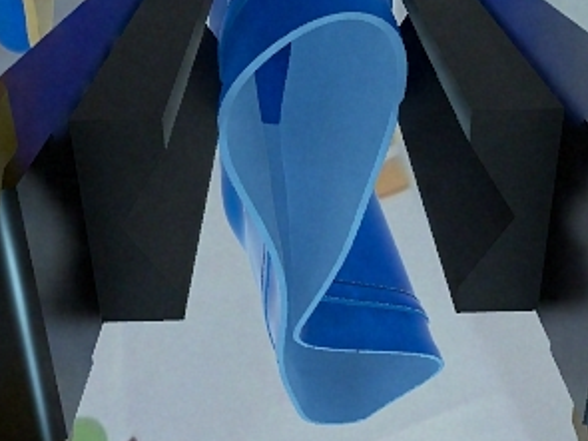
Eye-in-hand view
Operator: Is the blue garden boot @ 292,16 nearer than 0.17 meters to the camera or not?
Robot: Yes
Operator: Estimate how far from the lens the spot at pixel 547,266 is. Measure in m.
Robot: About 0.071 meters
Operator: Tell me which of the spot at pixel 337,6 and the spot at pixel 583,82 sits nearer to the lens.
Robot: The spot at pixel 583,82
Operator: Less than 0.033 meters between the lens and the spot at pixel 499,168?
Robot: No
Operator: Estimate depth: the spot at pixel 178,316. Measure in m.
Robot: About 0.074 meters
Operator: camera to the spot at pixel 487,50 distance pls
Measure in m.
Robot: About 0.077 meters
Operator: For this image, determine the depth of the spot at pixel 168,176. Measure in m.
Robot: About 0.084 meters
